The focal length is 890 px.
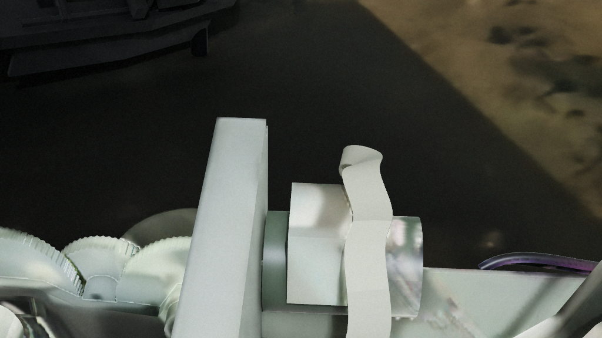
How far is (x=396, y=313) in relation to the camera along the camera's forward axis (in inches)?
9.10

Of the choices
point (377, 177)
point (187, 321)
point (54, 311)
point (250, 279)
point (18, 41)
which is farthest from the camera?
point (18, 41)

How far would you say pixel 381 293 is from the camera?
196 mm

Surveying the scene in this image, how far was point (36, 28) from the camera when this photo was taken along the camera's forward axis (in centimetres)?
38.8

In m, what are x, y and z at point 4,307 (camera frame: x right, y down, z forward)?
(-0.088, 0.041, 0.264)

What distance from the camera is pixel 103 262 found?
0.911ft

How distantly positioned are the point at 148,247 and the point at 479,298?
3.93 inches

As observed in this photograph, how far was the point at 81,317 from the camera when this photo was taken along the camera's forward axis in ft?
0.909

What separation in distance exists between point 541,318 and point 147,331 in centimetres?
12.0

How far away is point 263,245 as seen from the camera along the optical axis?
0.778 ft

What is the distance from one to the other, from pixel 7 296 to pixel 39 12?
0.167 meters

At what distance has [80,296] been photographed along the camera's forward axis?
0.277 m

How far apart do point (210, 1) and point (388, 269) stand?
9.69 inches

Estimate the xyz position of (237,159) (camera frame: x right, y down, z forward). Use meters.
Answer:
(-0.015, -0.002, 0.216)

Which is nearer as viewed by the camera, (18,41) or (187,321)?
(187,321)

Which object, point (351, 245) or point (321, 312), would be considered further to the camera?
point (321, 312)

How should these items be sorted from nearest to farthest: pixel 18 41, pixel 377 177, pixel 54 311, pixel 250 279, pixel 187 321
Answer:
pixel 187 321, pixel 250 279, pixel 377 177, pixel 54 311, pixel 18 41

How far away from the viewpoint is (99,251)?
275 millimetres

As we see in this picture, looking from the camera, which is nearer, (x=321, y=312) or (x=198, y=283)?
(x=198, y=283)

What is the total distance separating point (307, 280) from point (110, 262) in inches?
3.32

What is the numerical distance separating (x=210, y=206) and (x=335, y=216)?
33 mm

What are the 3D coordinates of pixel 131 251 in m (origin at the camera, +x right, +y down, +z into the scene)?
(-0.053, 0.026, 0.278)

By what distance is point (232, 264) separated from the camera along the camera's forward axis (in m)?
0.186
